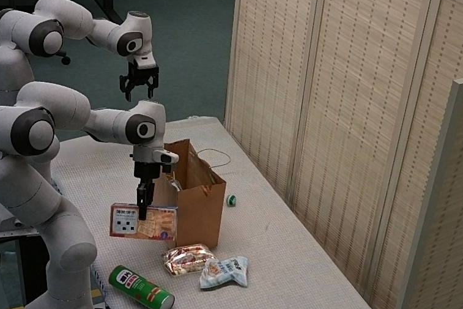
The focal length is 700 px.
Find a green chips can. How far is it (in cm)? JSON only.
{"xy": [150, 297], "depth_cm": 204.5}
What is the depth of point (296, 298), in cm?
220.6
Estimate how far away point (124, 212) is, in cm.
205.4
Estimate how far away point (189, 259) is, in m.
2.24
